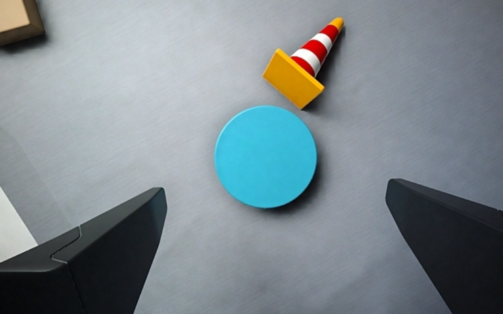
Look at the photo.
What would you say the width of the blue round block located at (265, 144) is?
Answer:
About 5.1 centimeters.
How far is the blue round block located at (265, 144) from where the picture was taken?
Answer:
About 13.9 centimeters.
